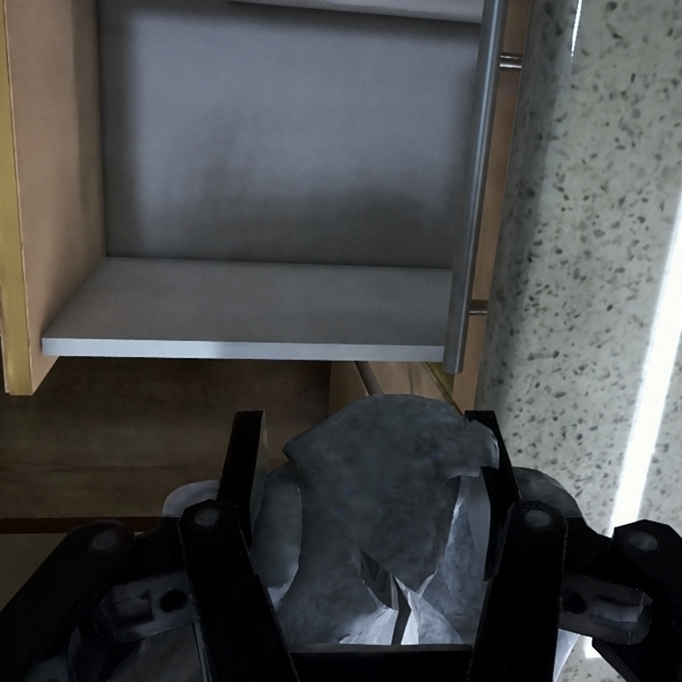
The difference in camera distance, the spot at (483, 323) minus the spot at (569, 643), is 10.0 inches.
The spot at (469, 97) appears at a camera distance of 27.4 inches.
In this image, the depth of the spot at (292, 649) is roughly 4.7 inches.
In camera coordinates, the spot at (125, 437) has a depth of 48.7 inches.
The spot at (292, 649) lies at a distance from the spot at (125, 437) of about 46.5 inches.
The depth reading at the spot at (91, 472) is 49.3 inches.
